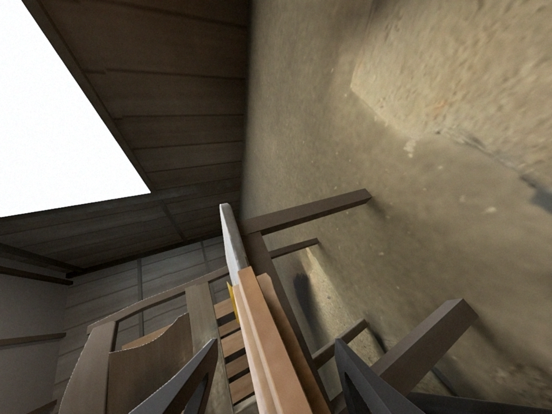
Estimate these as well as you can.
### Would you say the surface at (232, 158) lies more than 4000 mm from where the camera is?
no

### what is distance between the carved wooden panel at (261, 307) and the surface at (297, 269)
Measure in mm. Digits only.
1212

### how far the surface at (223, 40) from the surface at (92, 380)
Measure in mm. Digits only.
1669

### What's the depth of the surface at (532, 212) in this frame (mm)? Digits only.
278

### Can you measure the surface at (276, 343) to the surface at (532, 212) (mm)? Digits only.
479

